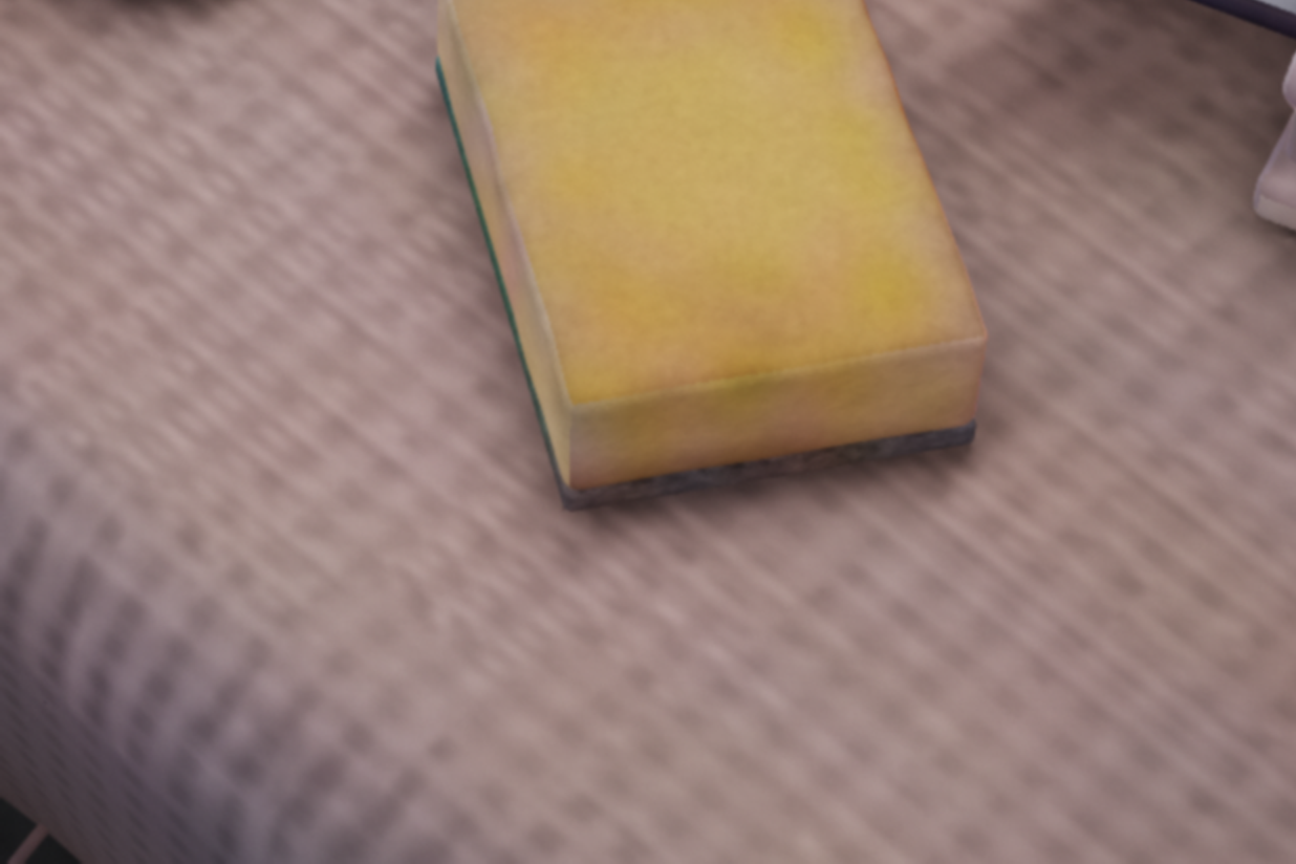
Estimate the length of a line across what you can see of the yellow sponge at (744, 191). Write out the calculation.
Physical span ≈ 7.3 cm
Opposite edges: (493, 265), (915, 142)
Apparent span = √((915 - 493)² + (265 - 142)²) = 440 px
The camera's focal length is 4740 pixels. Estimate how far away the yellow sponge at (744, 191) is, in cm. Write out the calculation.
Distance = focal length · physical span / apparent span = 4740 · 7.3 / 440 = 78.6 cm
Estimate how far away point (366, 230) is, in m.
0.806
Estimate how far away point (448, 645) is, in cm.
75.2
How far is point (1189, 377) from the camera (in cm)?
79.6
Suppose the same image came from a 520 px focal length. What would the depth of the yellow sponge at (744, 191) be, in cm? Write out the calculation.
Distance = focal length · physical span / apparent span = 520 · 7.3 / 440 = 8.6 cm
